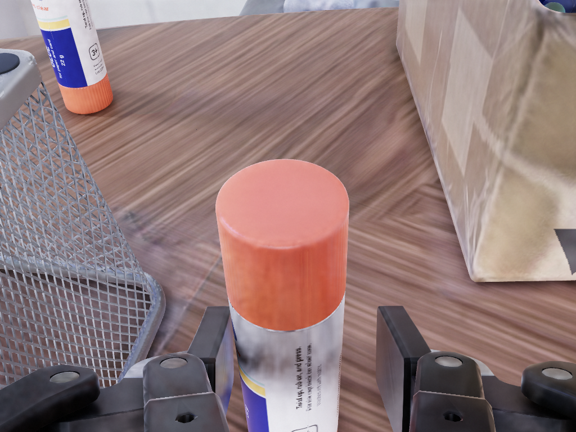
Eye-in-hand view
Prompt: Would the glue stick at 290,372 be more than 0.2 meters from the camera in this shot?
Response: Nope

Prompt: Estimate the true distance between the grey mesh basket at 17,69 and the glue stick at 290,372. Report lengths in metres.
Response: 0.101

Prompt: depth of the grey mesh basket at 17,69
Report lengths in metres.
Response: 0.151

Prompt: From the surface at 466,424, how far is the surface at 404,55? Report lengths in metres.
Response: 0.297

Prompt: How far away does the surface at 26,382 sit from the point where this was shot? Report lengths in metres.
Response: 0.108

